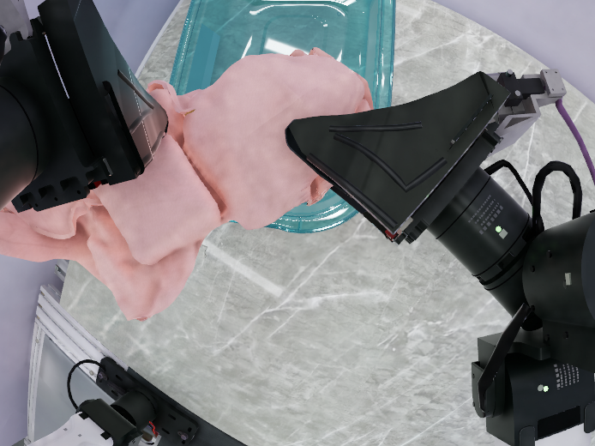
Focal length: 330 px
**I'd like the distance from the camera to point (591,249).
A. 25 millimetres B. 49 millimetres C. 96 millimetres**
C

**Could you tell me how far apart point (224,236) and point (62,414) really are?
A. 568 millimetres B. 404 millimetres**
A

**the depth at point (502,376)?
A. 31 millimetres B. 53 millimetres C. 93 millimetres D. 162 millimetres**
D

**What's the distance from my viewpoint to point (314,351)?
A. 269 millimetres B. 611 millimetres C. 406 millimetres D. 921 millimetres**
C

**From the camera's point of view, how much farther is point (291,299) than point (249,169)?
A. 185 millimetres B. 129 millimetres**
A

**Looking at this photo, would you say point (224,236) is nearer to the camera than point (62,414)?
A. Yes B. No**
A

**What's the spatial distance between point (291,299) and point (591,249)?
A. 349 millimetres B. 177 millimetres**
A

